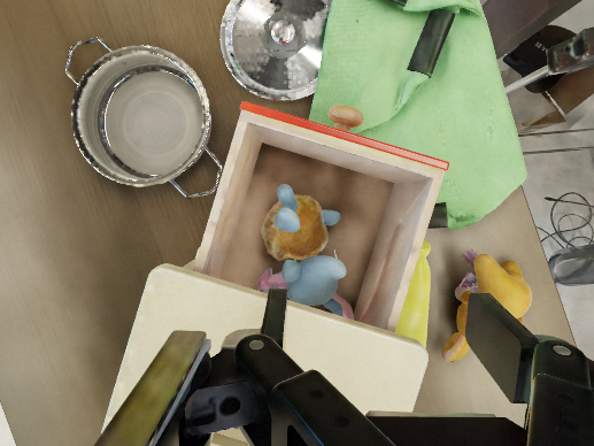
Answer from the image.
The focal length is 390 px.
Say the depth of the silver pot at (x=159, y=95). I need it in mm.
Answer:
302 millimetres
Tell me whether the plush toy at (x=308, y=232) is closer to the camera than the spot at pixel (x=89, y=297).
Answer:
yes
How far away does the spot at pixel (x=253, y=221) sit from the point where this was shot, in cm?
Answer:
29 centimetres
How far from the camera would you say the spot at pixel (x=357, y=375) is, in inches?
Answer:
8 inches
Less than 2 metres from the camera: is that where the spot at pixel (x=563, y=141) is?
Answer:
yes
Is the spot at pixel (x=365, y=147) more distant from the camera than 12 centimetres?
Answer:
yes
